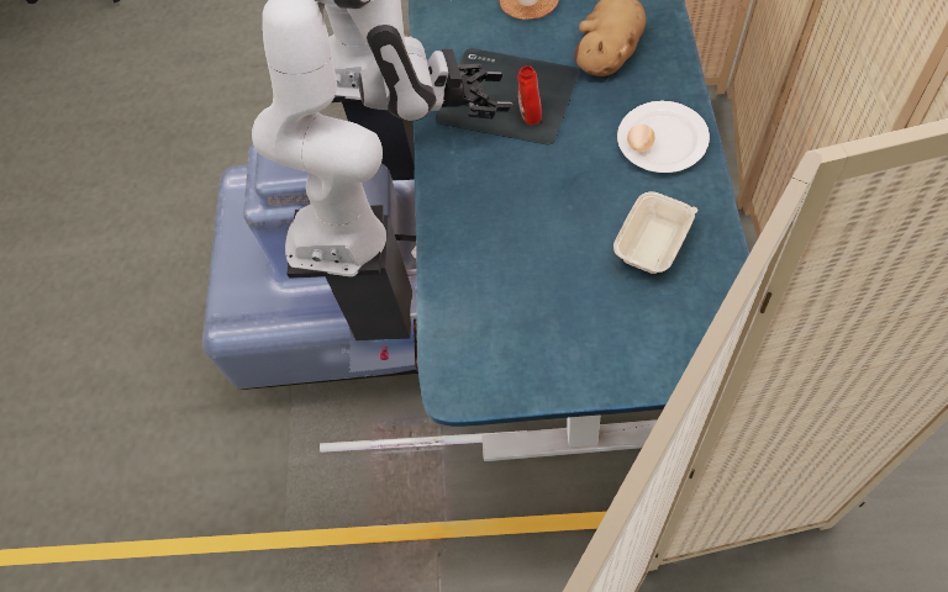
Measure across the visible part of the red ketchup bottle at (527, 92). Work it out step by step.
Physical span ≈ 14.0 cm
Edges: (524, 66), (532, 124)
Apparent span = sqrt((532 - 524)^2 + (124 - 66)^2) = 59 px
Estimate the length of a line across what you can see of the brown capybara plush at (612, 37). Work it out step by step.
Physical span ≈ 14.8 cm
Edges: (587, 15), (631, 54)
Apparent span = sqrt((631 - 587)^2 + (54 - 15)^2) = 59 px
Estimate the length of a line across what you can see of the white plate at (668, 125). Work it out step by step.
Physical span ≈ 20.7 cm
Edges: (617, 136), (709, 136)
Apparent span = 709 - 617 = 92 px
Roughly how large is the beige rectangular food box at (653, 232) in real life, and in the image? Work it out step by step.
Physical span ≈ 17.3 cm
Edges: (636, 267), (671, 197)
Apparent span = sqrt((671 - 636)^2 + (267 - 197)^2) = 78 px
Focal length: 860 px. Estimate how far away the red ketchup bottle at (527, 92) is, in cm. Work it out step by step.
Distance = focal length * physical span / apparent span = 860 * 14.0 / 59 = 204.1 cm
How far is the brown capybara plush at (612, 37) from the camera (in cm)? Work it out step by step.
Distance = focal length * physical span / apparent span = 860 * 14.8 / 59 = 215.7 cm
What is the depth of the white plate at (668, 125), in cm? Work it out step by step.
Distance = focal length * physical span / apparent span = 860 * 20.7 / 92 = 193.5 cm
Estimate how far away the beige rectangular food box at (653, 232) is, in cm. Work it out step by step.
Distance = focal length * physical span / apparent span = 860 * 17.3 / 78 = 190.7 cm
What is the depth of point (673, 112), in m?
1.982
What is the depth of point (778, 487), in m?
1.752
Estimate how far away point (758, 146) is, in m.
2.477
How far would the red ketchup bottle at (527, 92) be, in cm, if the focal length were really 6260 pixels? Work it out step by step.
Distance = focal length * physical span / apparent span = 6260 * 14.0 / 59 = 1485.4 cm
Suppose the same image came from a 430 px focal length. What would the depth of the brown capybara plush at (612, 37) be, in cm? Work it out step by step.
Distance = focal length * physical span / apparent span = 430 * 14.8 / 59 = 107.9 cm
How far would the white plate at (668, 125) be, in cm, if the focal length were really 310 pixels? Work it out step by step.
Distance = focal length * physical span / apparent span = 310 * 20.7 / 92 = 69.8 cm
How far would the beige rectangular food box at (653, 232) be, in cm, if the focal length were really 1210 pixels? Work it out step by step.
Distance = focal length * physical span / apparent span = 1210 * 17.3 / 78 = 268.4 cm
